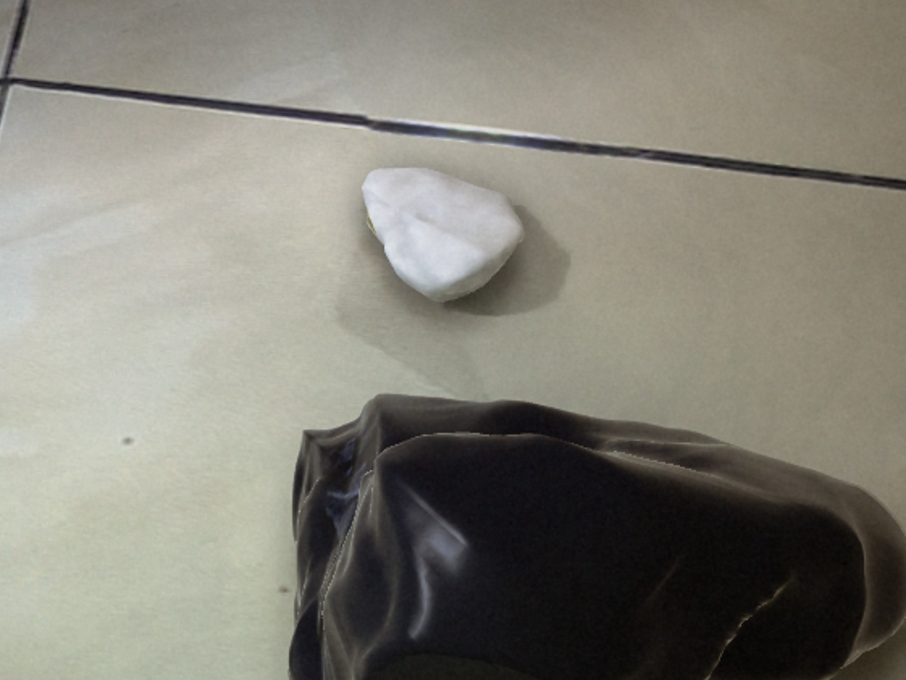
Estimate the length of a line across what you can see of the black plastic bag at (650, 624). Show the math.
Real span ≈ 21.9 cm
Endpoints: (294, 615), (896, 631)
Span in pixels = √((896 − 294)² + (631 − 615)²) = 602 px
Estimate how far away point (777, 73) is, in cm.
170.7
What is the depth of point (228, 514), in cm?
160.7
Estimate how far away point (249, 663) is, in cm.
157.2
